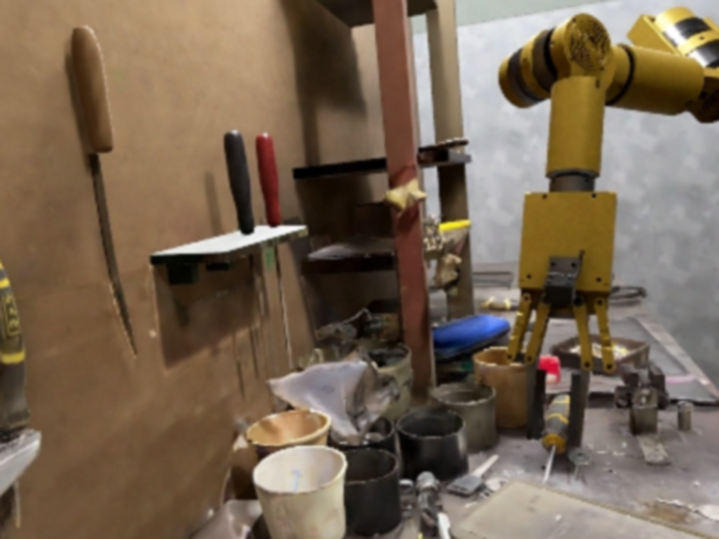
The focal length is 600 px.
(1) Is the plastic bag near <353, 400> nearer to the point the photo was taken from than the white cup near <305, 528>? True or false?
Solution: false
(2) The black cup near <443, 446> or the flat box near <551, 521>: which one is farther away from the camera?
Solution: the black cup
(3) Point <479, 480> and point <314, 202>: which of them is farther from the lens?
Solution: point <314, 202>
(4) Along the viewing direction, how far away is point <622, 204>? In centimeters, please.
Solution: 176.6 centimeters
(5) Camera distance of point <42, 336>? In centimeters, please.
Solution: 35.4 centimeters
